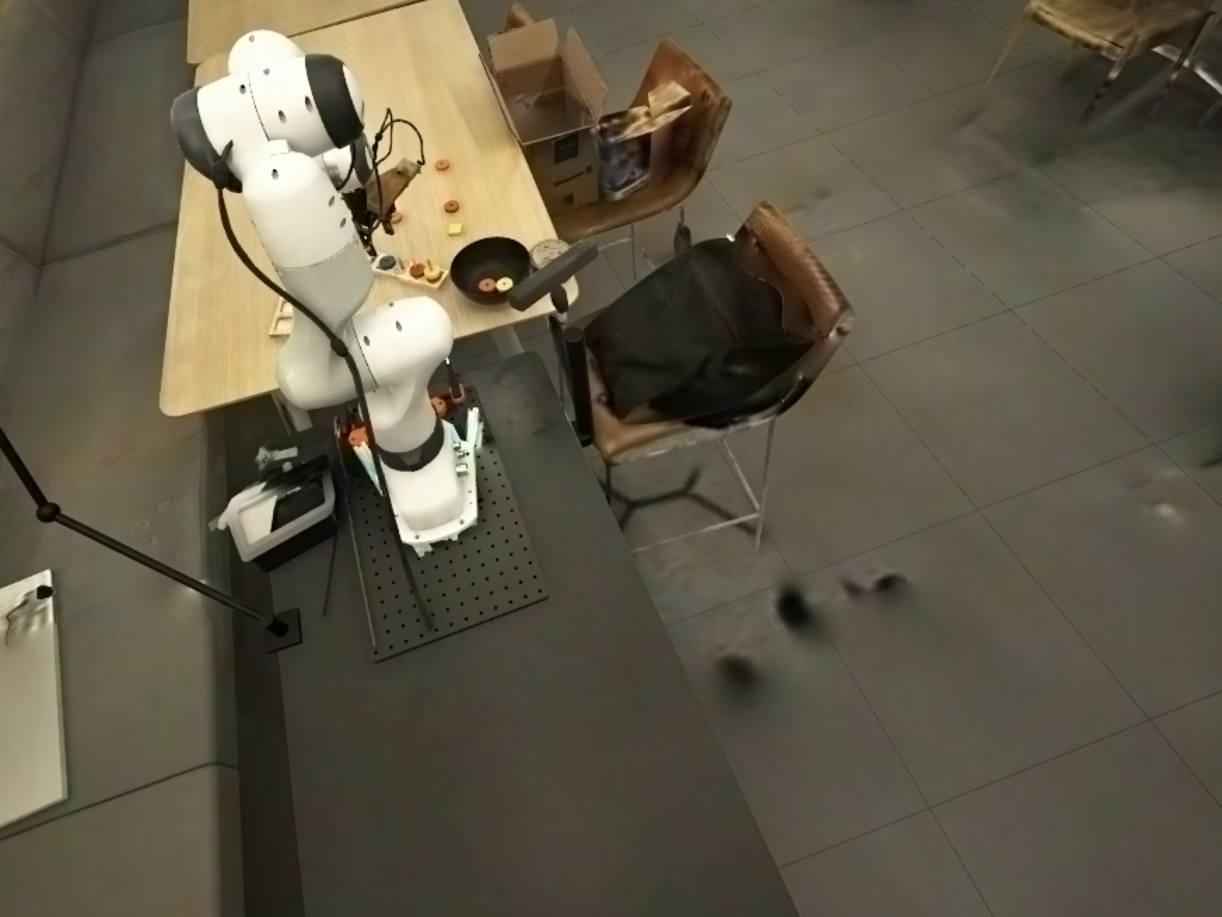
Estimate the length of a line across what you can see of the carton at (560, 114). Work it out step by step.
Physical size ~ 52.3 cm
Edge pixels: (523, 26), (597, 200)
Apparent size = sqrt((597 - 523)**2 + (200 - 26)**2) = 189 px
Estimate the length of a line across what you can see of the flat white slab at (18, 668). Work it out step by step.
Physical size ~ 47.5 cm
Edge pixels: (18, 581), (18, 820)
Apparent size = 820 - 581 = 239 px
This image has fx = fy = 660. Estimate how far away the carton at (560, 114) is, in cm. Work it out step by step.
Depth = focal length * physical size / apparent size = 660 * 52.3 / 189 = 182.6 cm
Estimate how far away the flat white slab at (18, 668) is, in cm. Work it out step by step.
Depth = focal length * physical size / apparent size = 660 * 47.5 / 239 = 131.2 cm
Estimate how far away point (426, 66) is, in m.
2.01
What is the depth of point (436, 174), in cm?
169.3
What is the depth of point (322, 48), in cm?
217.6
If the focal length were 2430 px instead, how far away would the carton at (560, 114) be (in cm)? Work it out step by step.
Depth = focal length * physical size / apparent size = 2430 * 52.3 / 189 = 672.4 cm
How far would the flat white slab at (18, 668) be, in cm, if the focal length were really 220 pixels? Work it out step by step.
Depth = focal length * physical size / apparent size = 220 * 47.5 / 239 = 43.7 cm
